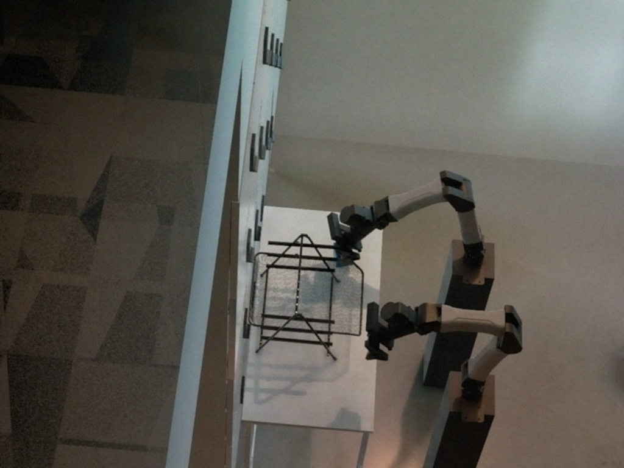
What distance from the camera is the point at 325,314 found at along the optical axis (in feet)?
14.29

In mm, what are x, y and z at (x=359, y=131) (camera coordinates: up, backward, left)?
(428, -5891, -197)

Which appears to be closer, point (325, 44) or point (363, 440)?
point (363, 440)

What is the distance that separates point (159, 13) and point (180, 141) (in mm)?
269

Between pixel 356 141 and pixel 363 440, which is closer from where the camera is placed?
pixel 363 440

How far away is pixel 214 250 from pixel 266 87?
1992 mm

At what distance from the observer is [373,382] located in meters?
4.35

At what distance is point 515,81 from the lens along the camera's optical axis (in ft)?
20.02

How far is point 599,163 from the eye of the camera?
5870 millimetres

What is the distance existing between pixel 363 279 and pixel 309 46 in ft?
6.46

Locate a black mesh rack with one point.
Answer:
(297, 317)

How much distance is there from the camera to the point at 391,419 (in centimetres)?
513.5

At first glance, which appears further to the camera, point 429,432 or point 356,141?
point 356,141

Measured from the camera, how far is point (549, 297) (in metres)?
5.48

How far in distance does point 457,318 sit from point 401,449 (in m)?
1.21

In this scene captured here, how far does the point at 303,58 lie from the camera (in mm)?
6101

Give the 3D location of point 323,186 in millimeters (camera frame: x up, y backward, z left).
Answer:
(194, -5718, -46)

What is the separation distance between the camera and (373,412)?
429.4 centimetres
